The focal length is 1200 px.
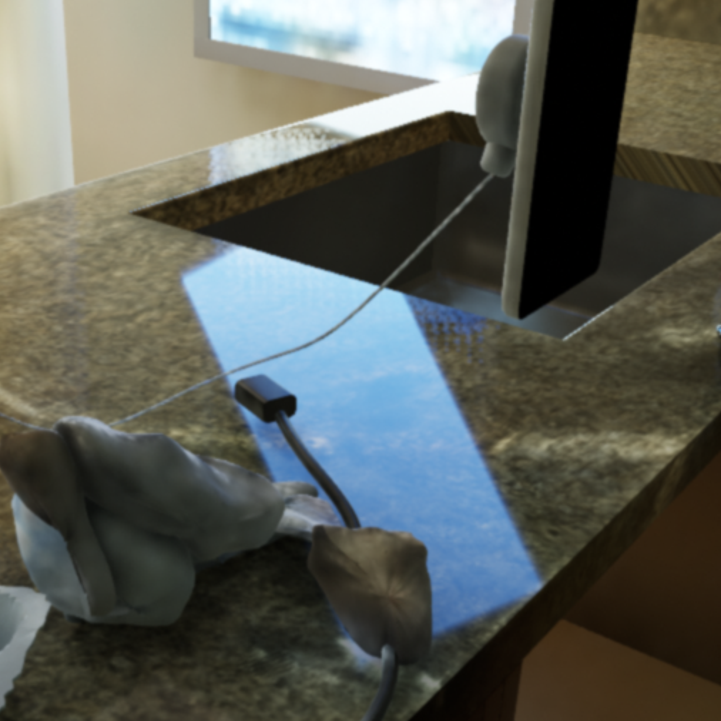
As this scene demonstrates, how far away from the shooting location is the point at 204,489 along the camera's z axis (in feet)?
1.535

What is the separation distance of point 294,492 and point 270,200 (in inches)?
24.92

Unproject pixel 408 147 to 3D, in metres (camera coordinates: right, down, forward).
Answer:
(0.052, -0.234, 1.344)

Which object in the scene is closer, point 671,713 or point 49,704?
point 49,704

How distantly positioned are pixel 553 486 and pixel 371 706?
21.0 cm

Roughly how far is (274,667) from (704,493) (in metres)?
1.177

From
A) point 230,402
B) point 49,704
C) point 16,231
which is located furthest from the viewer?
point 16,231

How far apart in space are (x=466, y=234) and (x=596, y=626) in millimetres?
637

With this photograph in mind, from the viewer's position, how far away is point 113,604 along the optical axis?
1.489 ft

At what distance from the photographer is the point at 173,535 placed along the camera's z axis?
1.537 ft

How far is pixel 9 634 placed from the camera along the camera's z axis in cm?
46.2

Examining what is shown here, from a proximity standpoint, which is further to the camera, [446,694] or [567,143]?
[446,694]

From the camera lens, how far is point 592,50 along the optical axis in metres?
0.417

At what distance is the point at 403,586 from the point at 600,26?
0.224m

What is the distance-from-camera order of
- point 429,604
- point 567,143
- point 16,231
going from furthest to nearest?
point 16,231 > point 429,604 > point 567,143

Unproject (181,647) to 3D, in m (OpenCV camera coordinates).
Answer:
(-0.074, 0.118, 0.489)

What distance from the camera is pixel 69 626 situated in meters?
0.498

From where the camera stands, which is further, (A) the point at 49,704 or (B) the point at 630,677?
(B) the point at 630,677

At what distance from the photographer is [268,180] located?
1150mm

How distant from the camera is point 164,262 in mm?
901

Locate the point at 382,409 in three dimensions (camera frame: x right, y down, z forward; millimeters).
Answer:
(13, 29, 697)

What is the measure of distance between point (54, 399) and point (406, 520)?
0.751ft

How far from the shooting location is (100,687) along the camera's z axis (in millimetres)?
464
